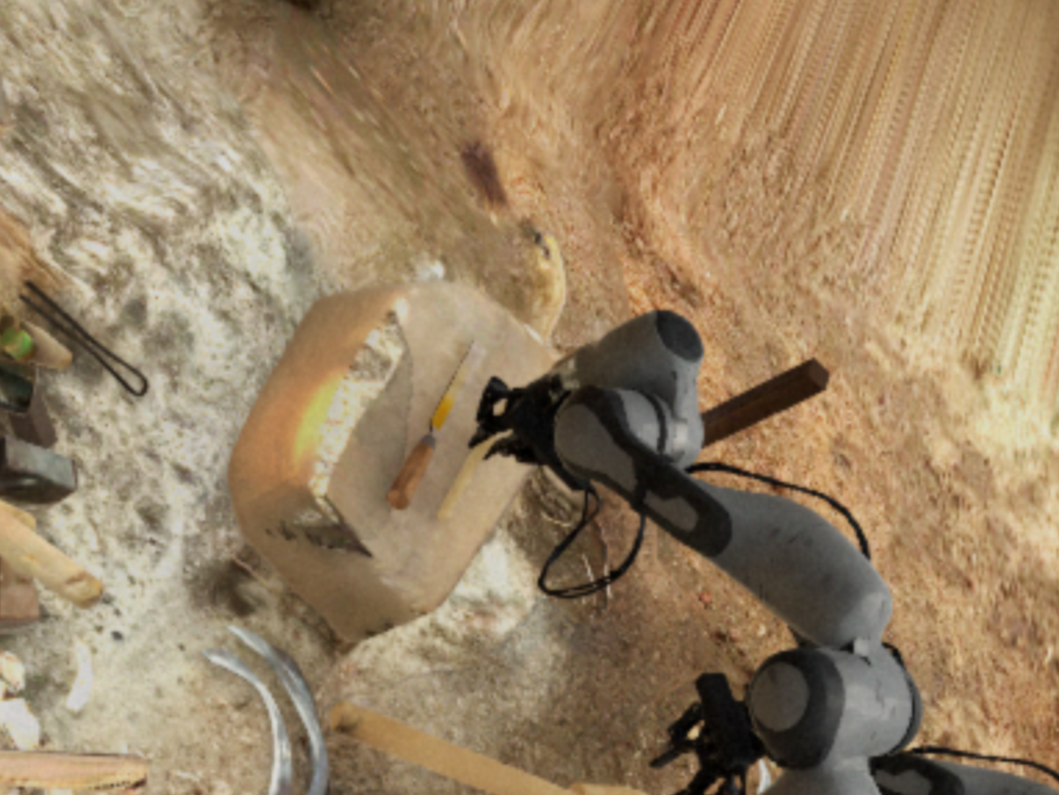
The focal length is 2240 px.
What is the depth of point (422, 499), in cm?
262.3
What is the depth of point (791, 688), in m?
2.190
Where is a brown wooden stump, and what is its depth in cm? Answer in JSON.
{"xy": [331, 555], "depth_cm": 259.1}
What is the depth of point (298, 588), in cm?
266.3
